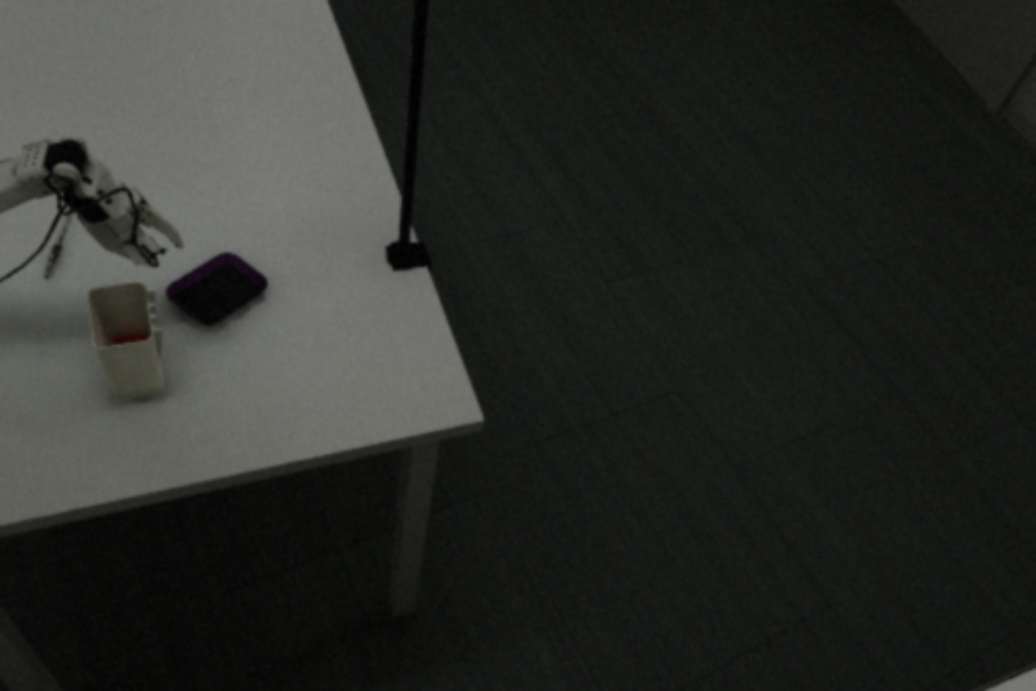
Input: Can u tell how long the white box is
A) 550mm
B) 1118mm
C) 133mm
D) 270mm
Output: C
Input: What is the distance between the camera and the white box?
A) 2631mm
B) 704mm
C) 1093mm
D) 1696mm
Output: C
